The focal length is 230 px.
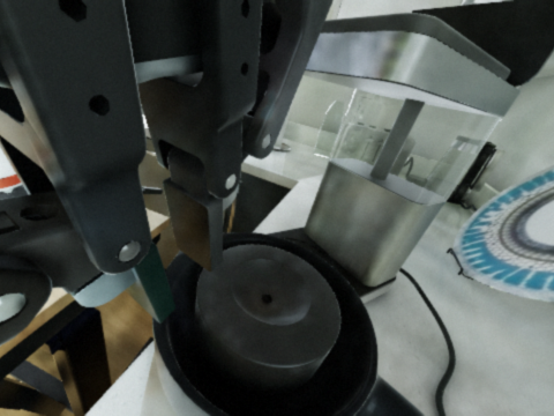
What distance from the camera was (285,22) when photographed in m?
0.066

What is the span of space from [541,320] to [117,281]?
0.723 meters

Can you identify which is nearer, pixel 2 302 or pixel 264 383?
pixel 2 302

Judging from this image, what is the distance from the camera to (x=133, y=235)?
1.71 inches

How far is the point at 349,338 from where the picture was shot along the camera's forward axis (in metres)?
0.158

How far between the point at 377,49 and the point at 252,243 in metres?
0.169

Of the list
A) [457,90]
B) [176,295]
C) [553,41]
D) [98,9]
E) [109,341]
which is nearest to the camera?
[98,9]

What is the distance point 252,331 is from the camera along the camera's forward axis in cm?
11.4

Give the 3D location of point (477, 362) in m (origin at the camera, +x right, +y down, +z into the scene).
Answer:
(0.281, 0.221, 0.374)

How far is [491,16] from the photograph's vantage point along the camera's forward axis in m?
0.308

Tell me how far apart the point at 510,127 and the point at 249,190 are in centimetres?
107.3

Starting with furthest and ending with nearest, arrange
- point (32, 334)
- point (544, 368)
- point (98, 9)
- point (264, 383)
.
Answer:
point (544, 368), point (32, 334), point (264, 383), point (98, 9)

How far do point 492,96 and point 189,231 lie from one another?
1.055 ft

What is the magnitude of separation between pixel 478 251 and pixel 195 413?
70.7 cm

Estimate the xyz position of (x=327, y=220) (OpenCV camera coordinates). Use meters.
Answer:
(0.083, 0.022, 0.431)

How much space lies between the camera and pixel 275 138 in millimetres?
80

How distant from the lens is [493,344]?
41.3cm

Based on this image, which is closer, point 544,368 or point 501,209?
point 544,368

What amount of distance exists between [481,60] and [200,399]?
301 mm

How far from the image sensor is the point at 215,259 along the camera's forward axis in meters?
0.088

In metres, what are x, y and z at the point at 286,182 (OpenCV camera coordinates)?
(0.024, -0.096, 0.871)

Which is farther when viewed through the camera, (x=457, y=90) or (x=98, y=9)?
(x=457, y=90)

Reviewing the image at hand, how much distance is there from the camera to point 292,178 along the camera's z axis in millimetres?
867
